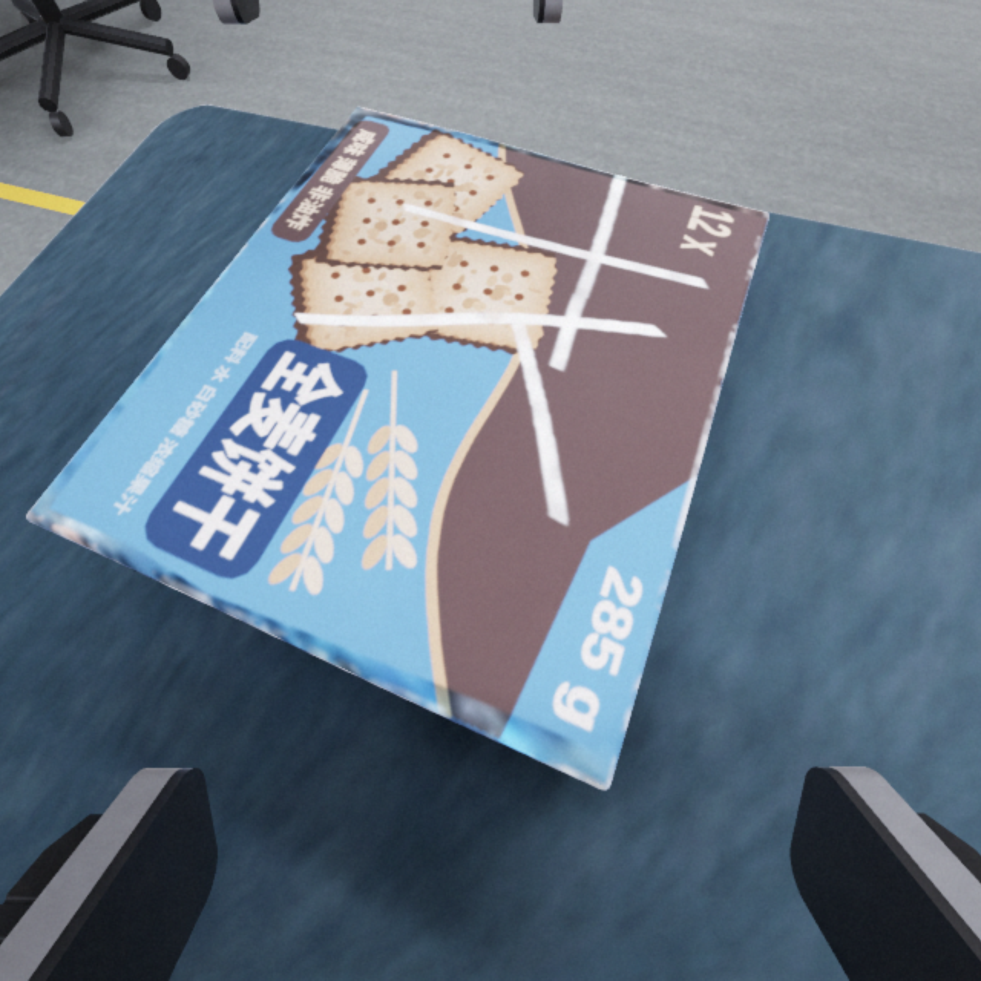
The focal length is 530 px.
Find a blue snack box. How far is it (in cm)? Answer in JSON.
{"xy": [339, 462], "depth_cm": 12.6}
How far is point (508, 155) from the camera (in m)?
0.17
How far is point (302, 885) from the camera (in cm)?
13.2
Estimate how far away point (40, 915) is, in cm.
5.3
